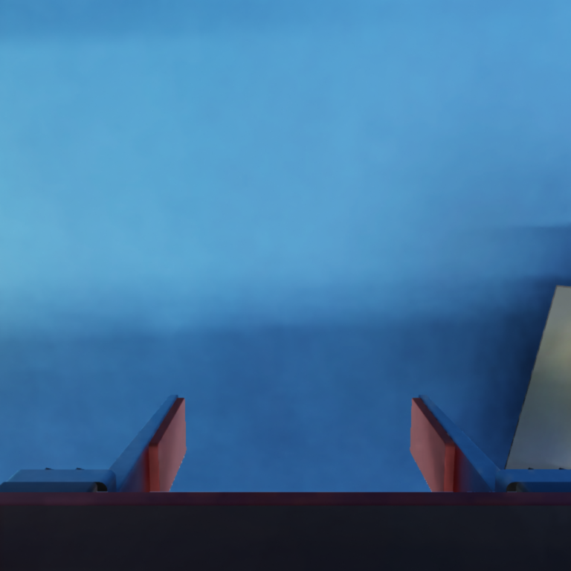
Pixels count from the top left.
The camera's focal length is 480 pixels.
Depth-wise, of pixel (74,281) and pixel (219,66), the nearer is pixel (219,66).
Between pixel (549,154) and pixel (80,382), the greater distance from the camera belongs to pixel (80,382).
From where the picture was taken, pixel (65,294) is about 62.1 cm away.
